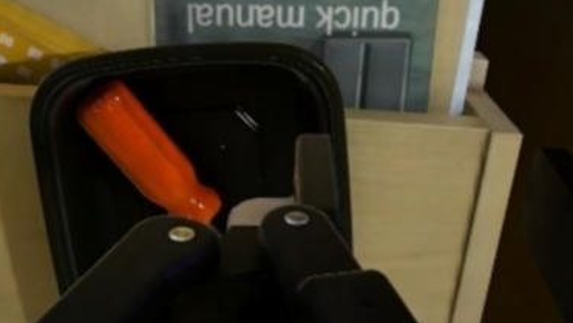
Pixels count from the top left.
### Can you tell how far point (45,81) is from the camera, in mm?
approx. 342 mm

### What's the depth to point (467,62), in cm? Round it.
approx. 43 cm

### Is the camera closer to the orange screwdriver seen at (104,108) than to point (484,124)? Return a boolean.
true

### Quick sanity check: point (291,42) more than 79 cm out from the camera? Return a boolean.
false

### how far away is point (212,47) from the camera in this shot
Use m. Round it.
approx. 0.34 m

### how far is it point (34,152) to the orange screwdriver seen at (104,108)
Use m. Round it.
approx. 0.04 m

